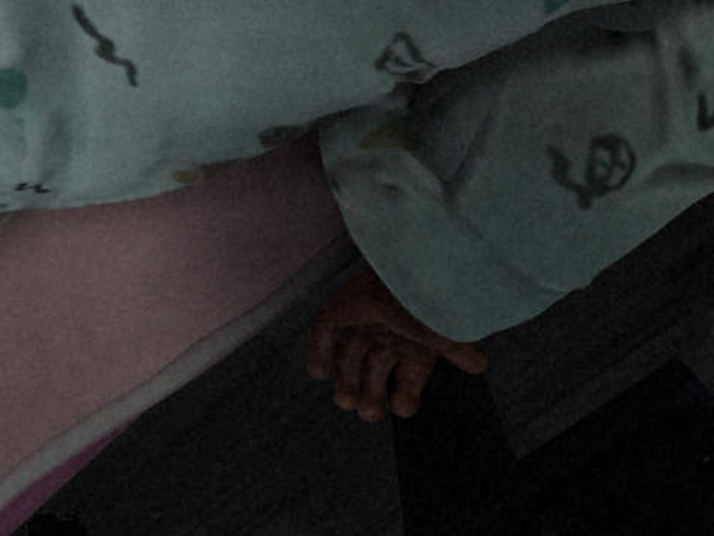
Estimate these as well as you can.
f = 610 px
<question>What's the z-distance of pixel <99, 32> from the camera? [inches] No need to be exact.</question>
<answer>4 inches</answer>
<question>If I'm looking through this camera, how far away is pixel <678, 123>? [inches] No need to be exact.</question>
<answer>5 inches</answer>
<question>Pixel <55, 518> is how far from pixel <512, 293>? [inches] No need to be exact.</question>
<answer>4 inches</answer>
<question>Pixel <55, 518> — depth? [inches] No need to be exact.</question>
<answer>3 inches</answer>
<question>the depth at pixel <243, 406>? [inches] No need to be exact.</question>
<answer>43 inches</answer>
<question>Who's closer to the camera, pixel <512, 293> or pixel <76, 374>?</question>
<answer>Pixel <512, 293></answer>
<question>what depth is pixel <421, 278> at
[inches] No need to be exact.</question>
<answer>5 inches</answer>
